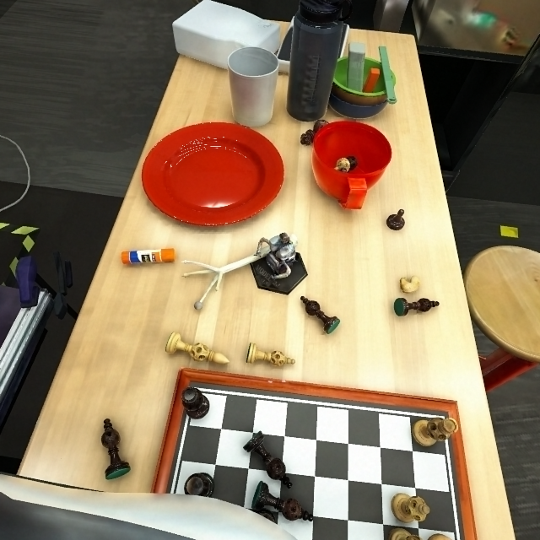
### How far does the red plate located at (x=235, y=175) sit from the dark water bottle located at (x=312, y=43)? Report lengths in inches. A rough figure will do. Format: JSON
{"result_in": 10}

### how far away is the red container located at (x=361, y=146) from the camera in this shot
Report lengths in inches. A rough figure will do. Format: JSON
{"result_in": 28}

### Of the two, the dark water bottle located at (x=312, y=43) and the light grey cup located at (x=261, y=73), which one is farther back? Format: JSON
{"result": "light grey cup"}

### In this picture, how far from the camera is the red plate located at (x=235, y=175)? Report lengths in inches. A rough figure will do. Format: JSON
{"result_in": 28}

